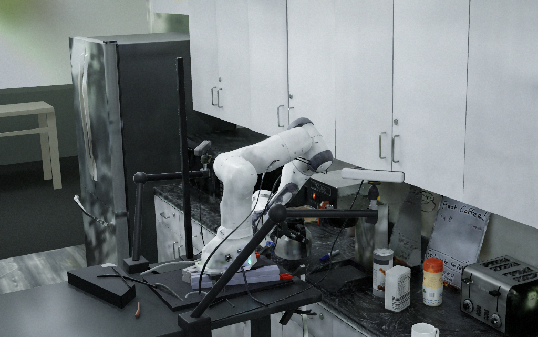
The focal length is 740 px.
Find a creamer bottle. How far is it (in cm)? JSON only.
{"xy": [430, 286], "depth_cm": 281.0}
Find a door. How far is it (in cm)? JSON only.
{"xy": [206, 31], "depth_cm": 429.4}
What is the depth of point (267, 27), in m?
3.634
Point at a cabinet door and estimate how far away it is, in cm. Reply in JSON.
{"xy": [436, 32], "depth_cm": 257.7}
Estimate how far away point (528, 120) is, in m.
2.269
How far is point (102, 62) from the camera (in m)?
4.388
